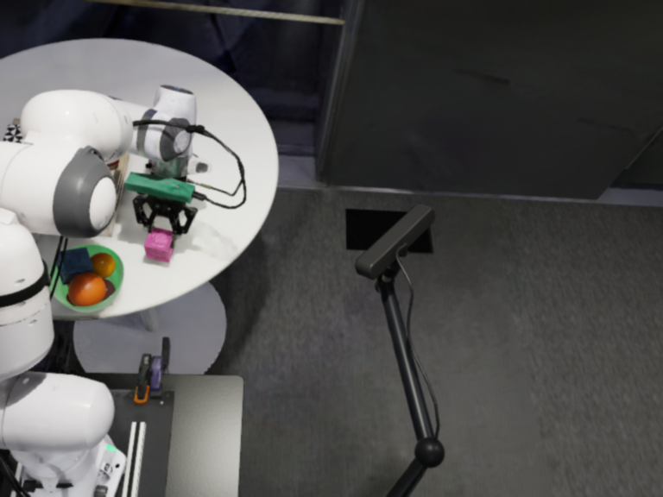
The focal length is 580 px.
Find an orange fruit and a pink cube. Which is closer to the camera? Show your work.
Orange fruit: at (78, 289), depth ≈ 115.6 cm
Pink cube: at (159, 252), depth ≈ 128.7 cm
Comparison: 115.6 < 128.7
Closer: orange fruit
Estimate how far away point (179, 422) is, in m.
1.225
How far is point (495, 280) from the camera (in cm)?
273.7
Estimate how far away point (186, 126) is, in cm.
103.6
